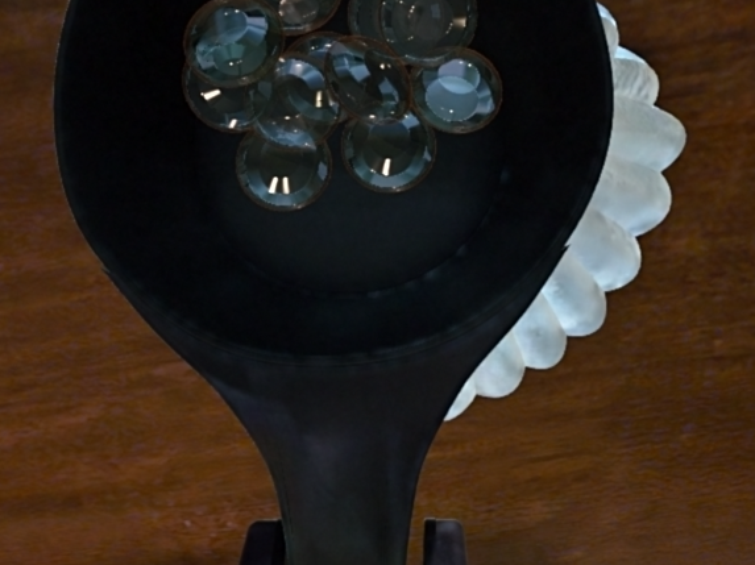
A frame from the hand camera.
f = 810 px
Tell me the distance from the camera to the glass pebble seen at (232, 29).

0.136 m.

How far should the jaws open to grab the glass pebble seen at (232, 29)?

0.017 m.

